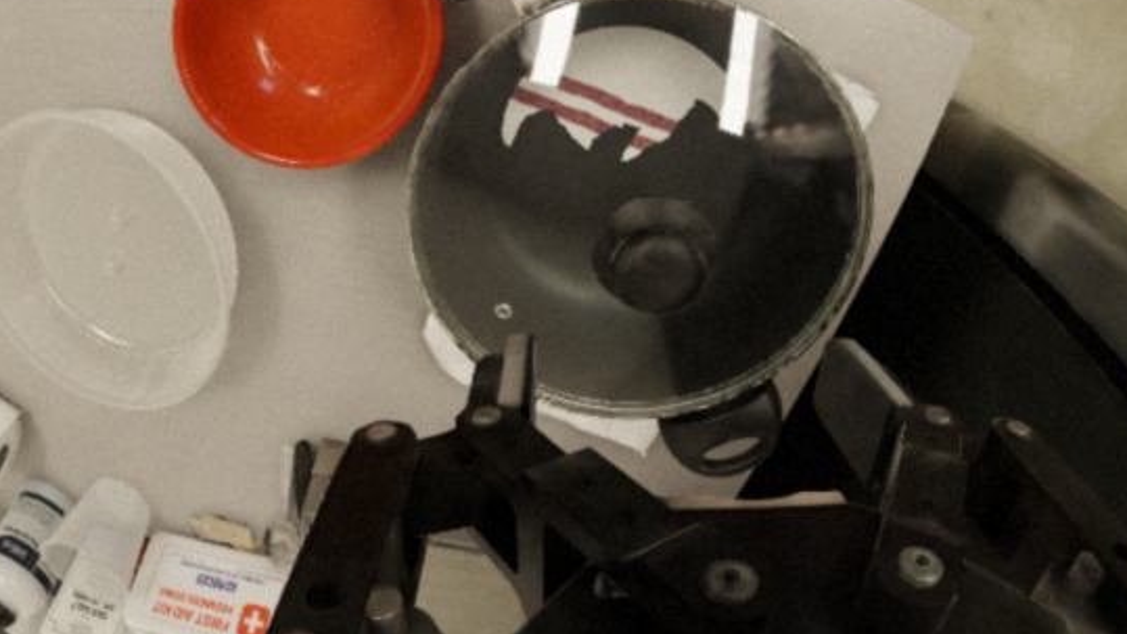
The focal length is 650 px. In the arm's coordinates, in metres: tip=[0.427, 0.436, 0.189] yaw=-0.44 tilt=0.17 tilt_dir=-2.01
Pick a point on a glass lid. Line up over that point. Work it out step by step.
Glass lid: at (613, 239)
Where the gripper would land: (625, 169)
Error right in the picture ≈ -0.005 m
Error up in the picture ≈ -0.032 m
Picture right, in the arm's axes = (cos(yaw), sin(yaw)) = (cos(-0.44), sin(-0.44)) = (0.905, -0.426)
Picture up, in the arm's axes = (-sin(yaw), cos(yaw)) = (0.426, 0.905)
Move = error right · picture right + error up · picture up = -0.005 · (0.905, -0.426) + (-0.032) · (0.426, 0.905) = (-0.018, -0.027) m
Goal = tip + move = (0.427, 0.436) + (-0.018, -0.027) = (0.409, 0.409) m
Length of the move = √((-0.018)² + (-0.027)²) = 0.032 m
Lined up already (within 0.02 m)? 0.032 ≥ 0.02, so no
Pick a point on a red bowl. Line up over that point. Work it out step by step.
Red bowl: at (300, 7)
Where the gripper would land: (625, 169)
Error right in the picture ≈ -0.189 m
Error up in the picture ≈ 0.070 m
Picture right, in the arm's axes = (cos(yaw), sin(yaw)) = (cos(-0.44), sin(-0.44)) = (0.905, -0.426)
Picture up, in the arm's axes = (-sin(yaw), cos(yaw)) = (0.426, 0.905)
Move = error right · picture right + error up · picture up = -0.189 · (0.905, -0.426) + 0.070 · (0.426, 0.905) = (-0.141, 0.144) m
Goal = tip + move = (0.427, 0.436) + (-0.141, 0.144) = (0.286, 0.580) m
Length of the move = √((-0.141)² + 0.144²) = 0.202 m
Lined up already (within 0.02 m)? 0.202 ≥ 0.02, so no
